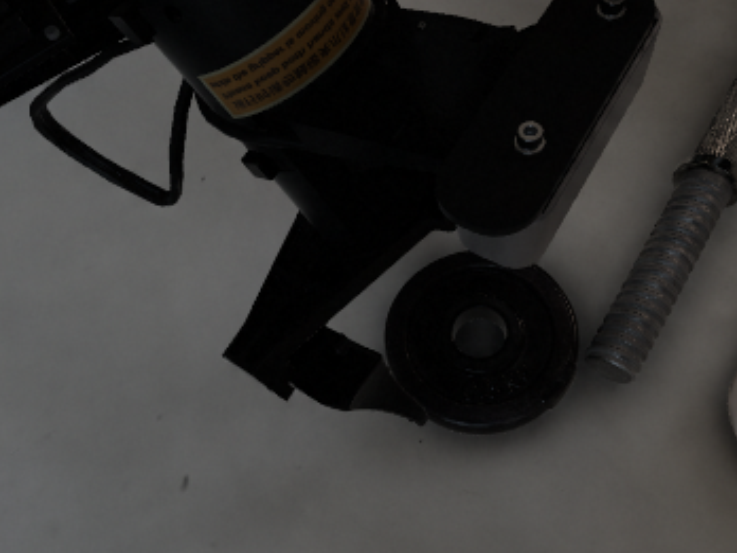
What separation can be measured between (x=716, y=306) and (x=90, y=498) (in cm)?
32.1

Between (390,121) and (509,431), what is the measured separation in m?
0.17

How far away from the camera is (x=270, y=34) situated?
0.510ft

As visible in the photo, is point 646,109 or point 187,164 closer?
point 646,109

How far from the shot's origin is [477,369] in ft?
0.92

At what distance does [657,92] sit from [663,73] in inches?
0.57

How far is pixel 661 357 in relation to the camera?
0.28 m

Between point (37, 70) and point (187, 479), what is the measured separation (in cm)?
31.5

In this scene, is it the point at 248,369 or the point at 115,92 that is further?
the point at 115,92

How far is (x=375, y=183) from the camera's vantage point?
0.611ft

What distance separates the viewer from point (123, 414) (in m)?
0.32

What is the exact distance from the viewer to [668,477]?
10.15 inches

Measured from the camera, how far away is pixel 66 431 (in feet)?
1.05

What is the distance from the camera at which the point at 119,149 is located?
0.40 m

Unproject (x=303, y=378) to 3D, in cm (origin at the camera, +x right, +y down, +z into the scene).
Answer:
(-2.2, 3.5, 21.0)

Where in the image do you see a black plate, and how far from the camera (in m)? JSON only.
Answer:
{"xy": [547, 378], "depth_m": 0.271}

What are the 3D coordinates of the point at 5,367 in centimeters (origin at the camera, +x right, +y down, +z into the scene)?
(-20.1, 5.1, 34.6)

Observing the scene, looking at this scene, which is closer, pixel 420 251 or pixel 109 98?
pixel 420 251
